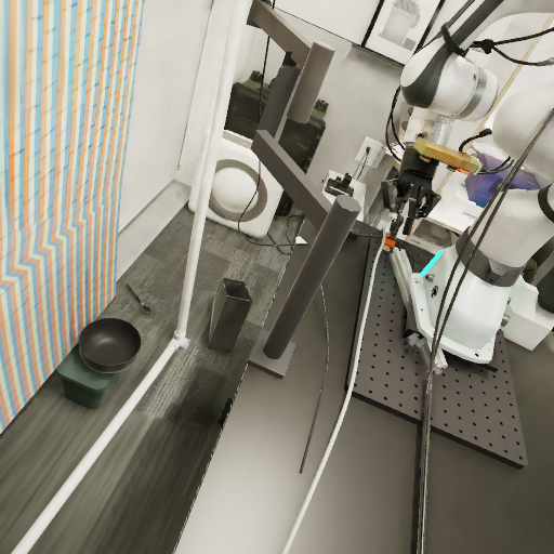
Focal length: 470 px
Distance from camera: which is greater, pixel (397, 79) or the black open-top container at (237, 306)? pixel (397, 79)
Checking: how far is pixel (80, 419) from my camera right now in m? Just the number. 1.46
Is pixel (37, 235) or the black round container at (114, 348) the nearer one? pixel (37, 235)
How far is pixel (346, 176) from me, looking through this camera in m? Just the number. 2.25
